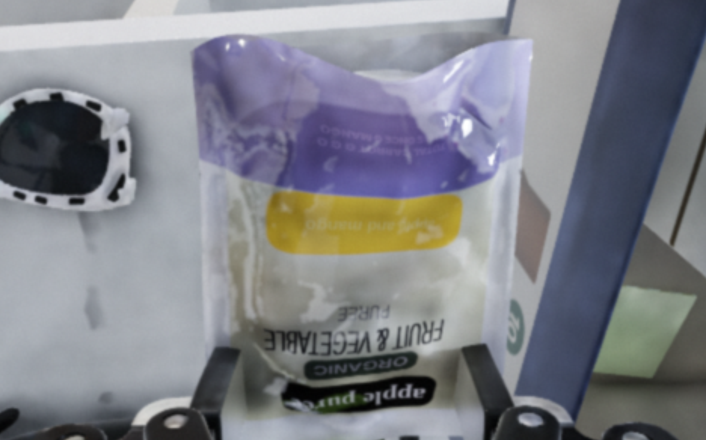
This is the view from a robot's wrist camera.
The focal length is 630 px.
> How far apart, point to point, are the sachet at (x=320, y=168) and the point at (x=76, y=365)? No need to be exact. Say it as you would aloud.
twenty-three centimetres
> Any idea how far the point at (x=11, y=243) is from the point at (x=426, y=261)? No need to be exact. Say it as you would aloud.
twenty centimetres
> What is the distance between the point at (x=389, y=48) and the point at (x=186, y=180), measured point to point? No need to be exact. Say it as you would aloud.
fourteen centimetres
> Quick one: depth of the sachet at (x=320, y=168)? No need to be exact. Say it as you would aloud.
thirteen centimetres
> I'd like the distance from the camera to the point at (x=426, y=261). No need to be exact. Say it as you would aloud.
fifteen centimetres
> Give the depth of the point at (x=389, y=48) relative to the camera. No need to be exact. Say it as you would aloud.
fifteen centimetres
